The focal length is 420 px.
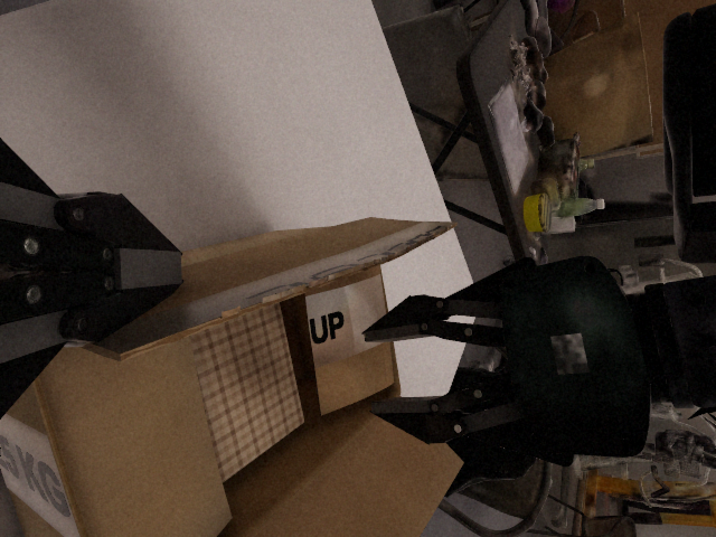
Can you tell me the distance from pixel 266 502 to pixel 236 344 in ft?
0.29

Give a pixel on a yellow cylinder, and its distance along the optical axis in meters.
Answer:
(535, 208), 1.205 meters

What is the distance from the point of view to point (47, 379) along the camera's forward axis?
148 millimetres

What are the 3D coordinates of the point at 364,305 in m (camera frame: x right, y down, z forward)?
(0.005, 0.027, 0.307)

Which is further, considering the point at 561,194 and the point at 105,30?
the point at 561,194

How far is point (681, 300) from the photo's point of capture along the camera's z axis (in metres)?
0.14

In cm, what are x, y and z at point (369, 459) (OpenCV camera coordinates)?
(0.8, 12.7, 27.8)

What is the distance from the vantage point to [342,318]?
0.974 feet

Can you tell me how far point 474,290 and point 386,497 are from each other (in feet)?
0.48

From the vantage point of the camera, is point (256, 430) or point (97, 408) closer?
point (97, 408)

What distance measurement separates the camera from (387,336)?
243 millimetres

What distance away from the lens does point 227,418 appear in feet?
0.81

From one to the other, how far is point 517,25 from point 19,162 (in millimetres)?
1501

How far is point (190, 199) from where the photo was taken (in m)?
0.30

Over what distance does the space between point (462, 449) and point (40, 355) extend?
120.1cm

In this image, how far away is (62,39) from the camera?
24.0 centimetres

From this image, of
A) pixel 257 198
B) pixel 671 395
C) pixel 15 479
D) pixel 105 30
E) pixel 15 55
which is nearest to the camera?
pixel 671 395

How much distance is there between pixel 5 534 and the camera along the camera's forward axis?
0.21 metres
